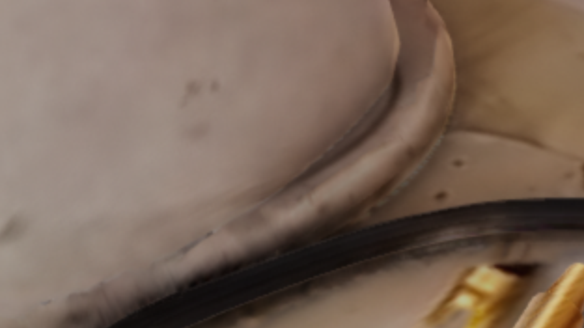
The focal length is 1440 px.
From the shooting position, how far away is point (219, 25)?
0.633 feet

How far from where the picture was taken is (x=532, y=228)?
20.6 centimetres

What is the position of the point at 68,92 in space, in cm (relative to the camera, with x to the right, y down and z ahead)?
(-2.9, -0.9, 18.6)

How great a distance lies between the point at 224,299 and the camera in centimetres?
20.2

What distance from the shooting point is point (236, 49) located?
19.5 centimetres

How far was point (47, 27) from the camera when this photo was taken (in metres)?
0.183

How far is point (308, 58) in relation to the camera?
204 millimetres

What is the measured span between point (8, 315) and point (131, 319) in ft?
0.057

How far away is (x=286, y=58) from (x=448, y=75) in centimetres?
3.7

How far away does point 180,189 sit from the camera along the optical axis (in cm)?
19.8

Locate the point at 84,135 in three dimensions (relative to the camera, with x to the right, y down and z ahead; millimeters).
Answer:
(-27, -4, 188)

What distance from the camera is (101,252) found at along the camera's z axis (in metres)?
0.197

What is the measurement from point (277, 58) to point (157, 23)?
20 millimetres

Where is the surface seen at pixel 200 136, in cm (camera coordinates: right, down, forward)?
(-1.2, -0.4, 19.6)

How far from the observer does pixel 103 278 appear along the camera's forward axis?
0.655 ft
